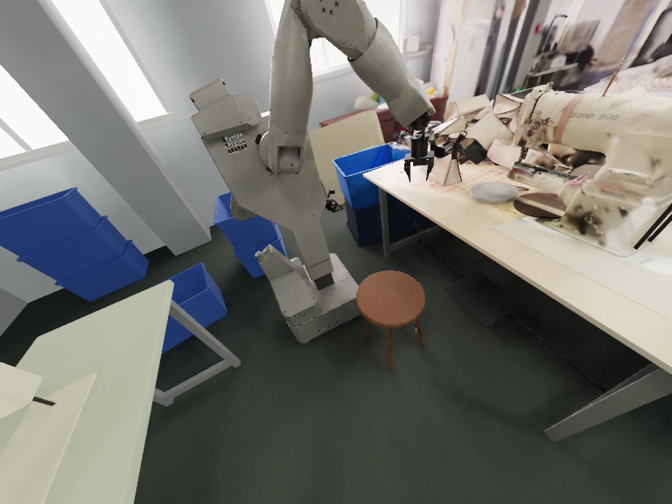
Please compute the straight-line distance between the beige bag at [458, 127] and the grey round disc at [486, 197]. Give it in cm. A rough figure will do. Reply in plain English.
The 3D distance between the beige bag at [458, 127] and the grey round disc at [486, 197] comes to 75 centimeters.
Report the point-to-point distance between the sewing machine at [639, 142] and the stool at [393, 294]. Give it in cm. A rough figure will do. Reply in plain English.
A straight line from the sewing machine at [639, 142] to the stool at [393, 294] would be 86 centimeters long.
Which is nearest the camera out of the sewing machine at [639, 142] and the beige bag at [458, 127]? Reply in plain English.
Between the sewing machine at [639, 142] and the beige bag at [458, 127], the one that comes first in depth is the sewing machine.
does the camera sit more than 50 centimeters from the grey round disc at [486, 197]
yes
